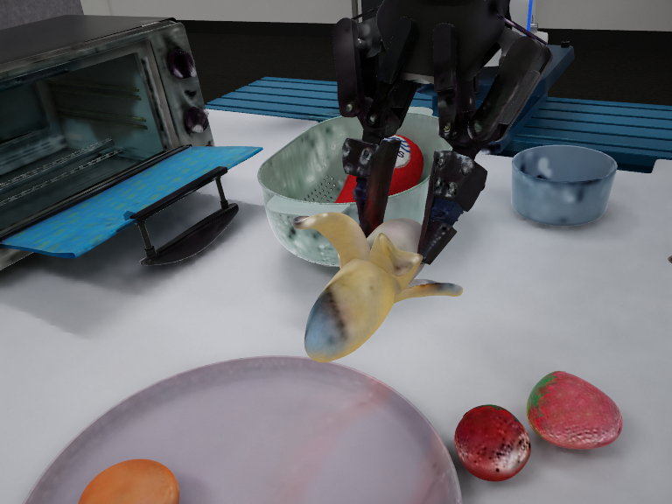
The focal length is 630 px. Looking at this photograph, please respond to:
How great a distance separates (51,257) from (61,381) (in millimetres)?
235

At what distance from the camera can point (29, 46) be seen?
0.717 metres

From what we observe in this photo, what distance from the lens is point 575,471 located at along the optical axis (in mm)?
404

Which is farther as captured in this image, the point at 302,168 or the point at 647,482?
the point at 302,168

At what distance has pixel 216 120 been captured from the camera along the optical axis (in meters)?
1.116

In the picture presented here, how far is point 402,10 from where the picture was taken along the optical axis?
0.373 metres

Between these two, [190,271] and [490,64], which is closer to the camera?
[190,271]

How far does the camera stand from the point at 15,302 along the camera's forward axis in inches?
24.93

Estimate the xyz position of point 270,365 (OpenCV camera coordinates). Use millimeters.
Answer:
(-52, 90, 499)

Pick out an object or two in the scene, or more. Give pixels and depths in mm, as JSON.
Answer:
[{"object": "round blue container", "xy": [537, 197], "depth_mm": 675}, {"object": "red strawberry", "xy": [500, 454], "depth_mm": 384}, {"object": "black toaster oven", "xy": [73, 103], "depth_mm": 898}, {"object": "banana", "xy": [361, 297], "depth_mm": 357}, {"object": "pink strawberry", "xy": [549, 410], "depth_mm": 402}]

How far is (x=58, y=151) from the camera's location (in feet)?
3.081

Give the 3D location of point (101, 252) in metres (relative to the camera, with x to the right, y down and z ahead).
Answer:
(-0.266, 0.001, 0.713)

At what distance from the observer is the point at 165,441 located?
445 millimetres

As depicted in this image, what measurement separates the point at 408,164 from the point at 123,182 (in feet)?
1.090

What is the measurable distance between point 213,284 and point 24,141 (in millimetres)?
450

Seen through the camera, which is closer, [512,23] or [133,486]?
[512,23]

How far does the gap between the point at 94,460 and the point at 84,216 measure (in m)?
0.297

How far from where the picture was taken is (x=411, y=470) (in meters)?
0.407
